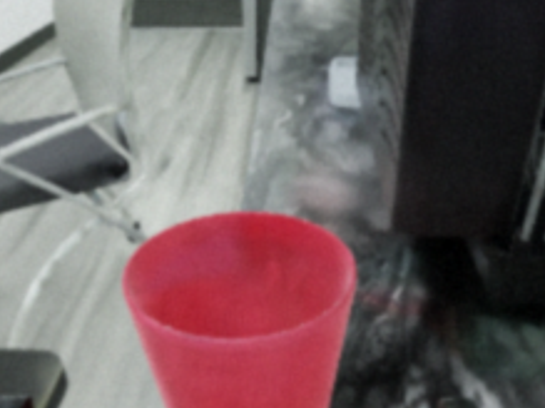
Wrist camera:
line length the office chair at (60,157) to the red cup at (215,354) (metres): 1.368
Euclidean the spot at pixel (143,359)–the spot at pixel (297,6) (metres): 0.962
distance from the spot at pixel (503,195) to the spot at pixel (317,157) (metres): 0.224
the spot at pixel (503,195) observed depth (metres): 0.275
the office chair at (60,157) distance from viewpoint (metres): 1.426
